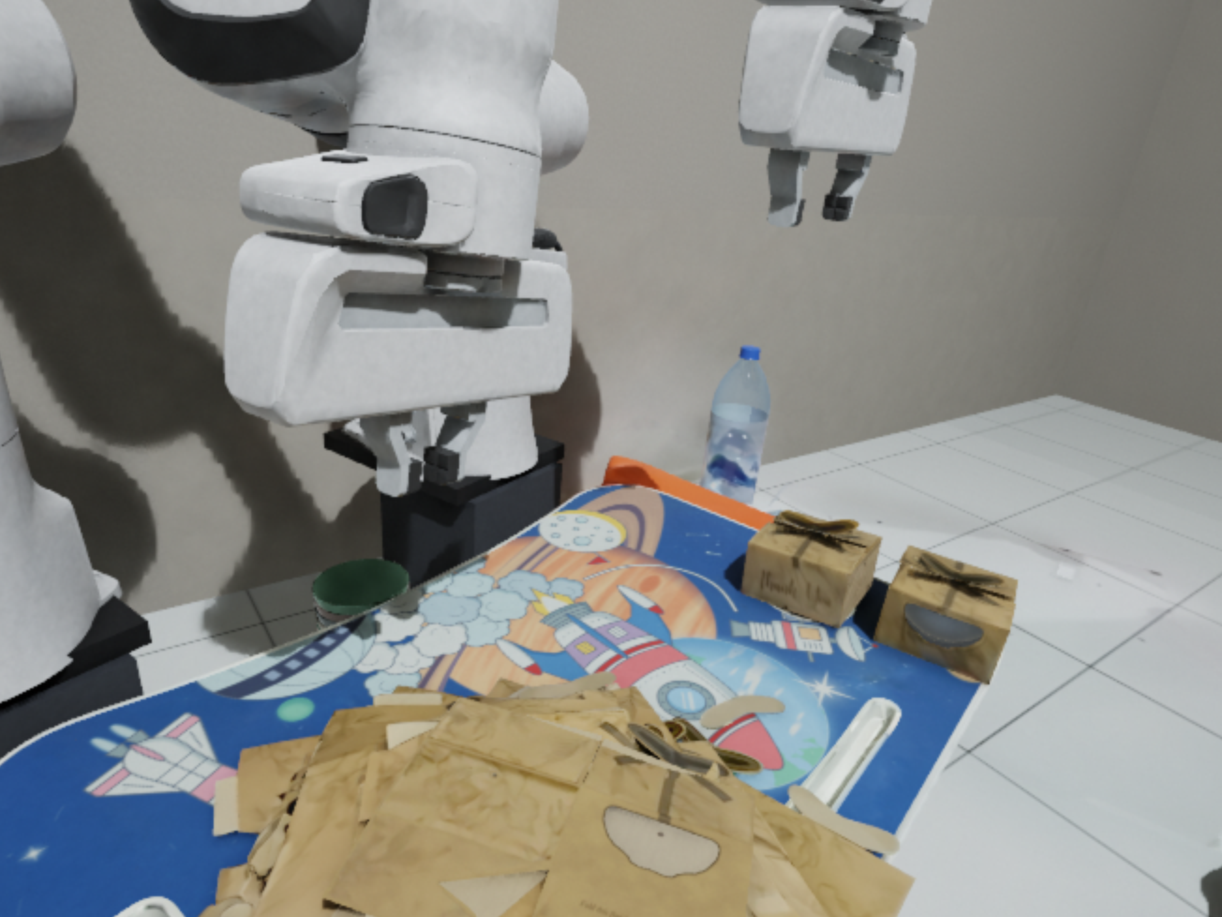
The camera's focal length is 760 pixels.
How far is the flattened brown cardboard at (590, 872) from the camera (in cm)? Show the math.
True span: about 16.5 cm
Opposite edges: (358, 840), (747, 895)
Span in pixels = sqrt((747 - 358)^2 + (895 - 840)^2) = 393 px
Distance = focal length * true span / span in pixels = 760 * 16.5 / 393 = 31.9 cm
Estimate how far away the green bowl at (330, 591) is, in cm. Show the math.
True span: about 7.7 cm
Opposite edges: (315, 600), (405, 570)
Span in pixels = sqrt((405 - 315)^2 + (600 - 570)^2) = 95 px
Distance = focal length * true span / span in pixels = 760 * 7.7 / 95 = 61.6 cm
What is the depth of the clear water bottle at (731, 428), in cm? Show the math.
True span: about 9.0 cm
Opposite edges: (708, 424), (764, 435)
Span in pixels = sqrt((764 - 708)^2 + (435 - 424)^2) = 57 px
Distance = focal length * true span / span in pixels = 760 * 9.0 / 57 = 120.0 cm
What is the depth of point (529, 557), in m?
0.65
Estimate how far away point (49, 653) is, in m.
0.46
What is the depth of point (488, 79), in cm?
31.3
